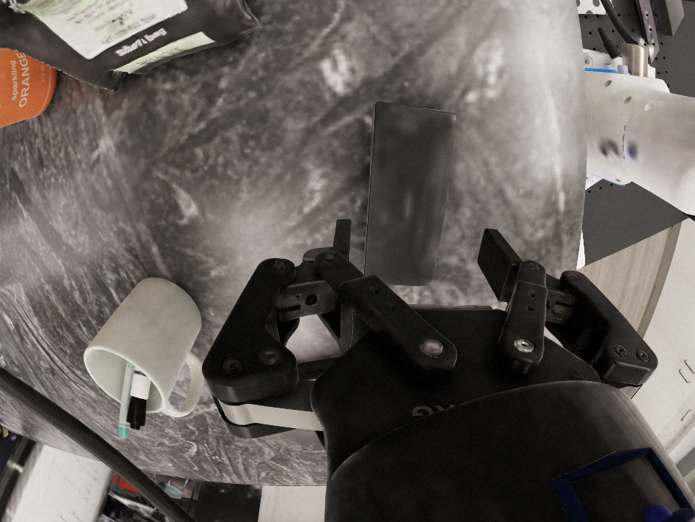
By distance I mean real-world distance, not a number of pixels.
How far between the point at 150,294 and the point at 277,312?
197mm

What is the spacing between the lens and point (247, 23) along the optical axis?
0.16 metres

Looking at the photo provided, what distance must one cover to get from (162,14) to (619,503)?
22.9cm

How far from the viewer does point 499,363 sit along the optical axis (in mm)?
76

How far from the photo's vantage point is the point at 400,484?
3.8 centimetres

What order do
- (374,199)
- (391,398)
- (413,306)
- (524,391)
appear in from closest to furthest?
(524,391), (391,398), (413,306), (374,199)

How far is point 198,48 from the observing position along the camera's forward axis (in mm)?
168

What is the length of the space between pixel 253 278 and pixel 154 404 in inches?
8.68

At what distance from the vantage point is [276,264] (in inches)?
4.54

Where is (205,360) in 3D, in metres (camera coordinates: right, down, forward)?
(-0.036, 0.024, 0.075)

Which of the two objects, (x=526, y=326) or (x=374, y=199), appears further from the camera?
(x=374, y=199)

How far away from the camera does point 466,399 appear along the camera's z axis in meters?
0.07

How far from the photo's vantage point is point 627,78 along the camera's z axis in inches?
8.97

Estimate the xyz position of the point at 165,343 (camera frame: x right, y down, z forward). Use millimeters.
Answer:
(-147, 64, 231)

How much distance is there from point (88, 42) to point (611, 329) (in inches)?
11.24

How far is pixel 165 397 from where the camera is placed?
0.714 feet

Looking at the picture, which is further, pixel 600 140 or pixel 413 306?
pixel 600 140
